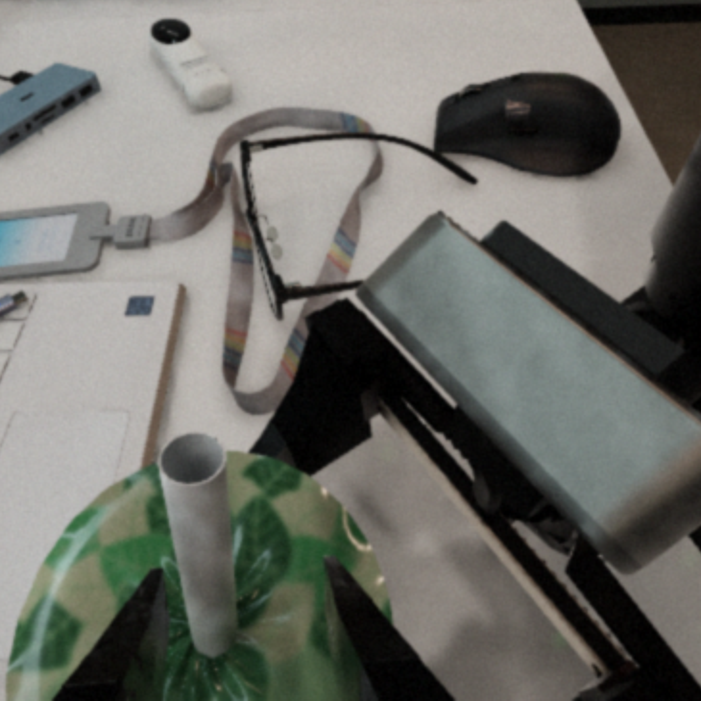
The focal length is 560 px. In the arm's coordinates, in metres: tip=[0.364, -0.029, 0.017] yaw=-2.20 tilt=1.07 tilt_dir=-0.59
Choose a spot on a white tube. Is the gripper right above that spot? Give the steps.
White tube: pixel (196, 477)
Spot straight below the gripper: (266, 636)
Offset right in the image ≈ -0.007 m
Offset up in the image ≈ 0.017 m
Image right, in the arm's axes = (cos(yaw), sin(yaw)) = (cos(-2.20), sin(-2.20)) = (-0.589, -0.808)
Image up, in the arm's axes = (-sin(yaw), cos(yaw)) = (0.808, -0.589)
Move = offset right * image right + offset up * image up = -0.007 * (-0.589, -0.808) + 0.017 * (0.808, -0.589) = (0.018, -0.004) m
Target = tip + move = (0.364, -0.029) + (0.018, -0.004) = (0.382, -0.033) m
Distance to move = sqrt(0.018^2 + (-0.004)^2) = 0.018 m
Lined up (within 0.02 m)? 0.018 < 0.02, so yes
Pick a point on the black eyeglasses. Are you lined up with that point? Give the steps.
Black eyeglasses: pixel (275, 281)
Spot straight below the gripper: (266, 636)
Offset right in the image ≈ 0.010 m
Offset up in the image ≈ 0.167 m
Image right, in the arm's axes = (cos(yaw), sin(yaw)) = (cos(-2.20), sin(-2.20)) = (-0.589, -0.808)
Image up, in the arm's axes = (-sin(yaw), cos(yaw)) = (0.808, -0.589)
Move = offset right * image right + offset up * image up = 0.010 * (-0.589, -0.808) + 0.167 * (0.808, -0.589) = (0.129, -0.106) m
Target = tip + move = (0.364, -0.029) + (0.129, -0.106) = (0.493, -0.135) m
Distance to move = sqrt(0.129^2 + (-0.106)^2) = 0.167 m
Lined up (within 0.02 m)? 0.167 >= 0.02, so no
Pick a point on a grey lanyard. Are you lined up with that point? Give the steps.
Grey lanyard: pixel (70, 227)
Spot straight below the gripper: (266, 636)
Offset right in the image ≈ -0.130 m
Offset up in the image ≈ 0.285 m
Image right, in the arm's axes = (cos(yaw), sin(yaw)) = (cos(-2.20), sin(-2.20)) = (-0.589, -0.808)
Image up, in the arm's axes = (-sin(yaw), cos(yaw)) = (0.808, -0.589)
Move = offset right * image right + offset up * image up = -0.130 * (-0.589, -0.808) + 0.285 * (0.808, -0.589) = (0.307, -0.063) m
Target = tip + move = (0.364, -0.029) + (0.307, -0.063) = (0.671, -0.092) m
Distance to move = sqrt(0.307^2 + (-0.063)^2) = 0.313 m
Lined up (within 0.02 m)? 0.313 >= 0.02, so no
